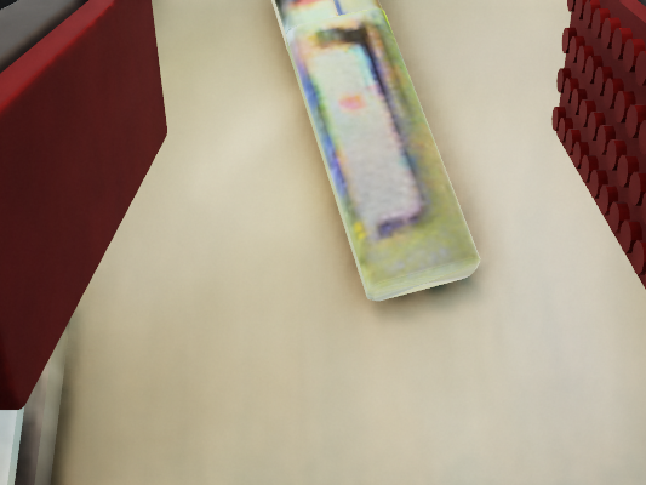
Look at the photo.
### Along the viewing direction, how far away is the small flat rectangular block near (393, 149) in mm? Answer in JSON.
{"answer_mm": 181}

### Can you tell how far the spot at (529, 117) is from the camera in mm? Answer in JSON.
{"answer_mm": 199}

### I'm wondering how far the spot at (552, 87) is from the spot at (456, 187). Measure in mm. Answer in JSON.
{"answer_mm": 38}

### camera to the spot at (461, 227) distance pls
Measure in mm. Answer in JSON.
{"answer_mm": 174}

